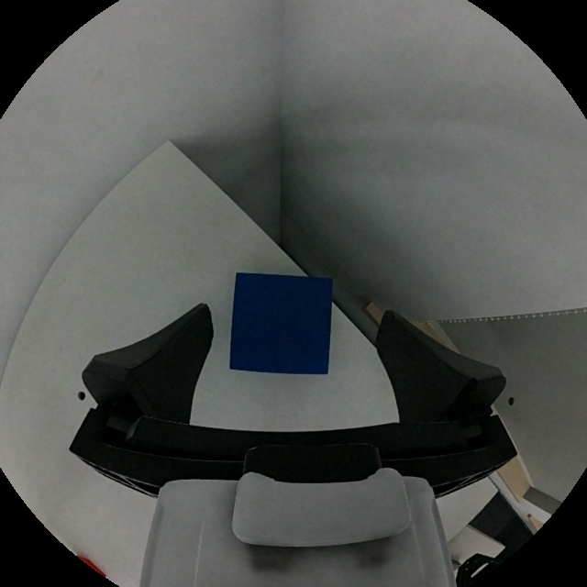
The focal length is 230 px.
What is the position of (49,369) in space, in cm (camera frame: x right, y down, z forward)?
(-26.1, 8.1, 14.4)

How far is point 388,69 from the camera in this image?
120 mm

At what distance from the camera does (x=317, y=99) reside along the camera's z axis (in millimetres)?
206

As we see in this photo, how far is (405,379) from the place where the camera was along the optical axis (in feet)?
0.295

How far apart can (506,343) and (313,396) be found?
17.75 inches

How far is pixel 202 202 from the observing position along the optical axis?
0.572 ft

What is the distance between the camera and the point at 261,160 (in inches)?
13.66

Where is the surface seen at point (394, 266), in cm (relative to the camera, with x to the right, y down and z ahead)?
(17.0, -4.5, 36.7)

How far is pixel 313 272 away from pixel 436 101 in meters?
0.694

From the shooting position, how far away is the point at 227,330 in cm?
16.3

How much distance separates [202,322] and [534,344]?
1.668ft

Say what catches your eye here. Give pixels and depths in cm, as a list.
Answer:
- blue cube (287,309): 11.7 cm

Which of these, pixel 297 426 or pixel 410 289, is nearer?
pixel 297 426

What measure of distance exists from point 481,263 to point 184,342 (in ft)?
0.932

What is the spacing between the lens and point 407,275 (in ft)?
1.159

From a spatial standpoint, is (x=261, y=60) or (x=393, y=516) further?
(x=261, y=60)

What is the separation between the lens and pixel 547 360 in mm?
238

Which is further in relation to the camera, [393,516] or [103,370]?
[103,370]
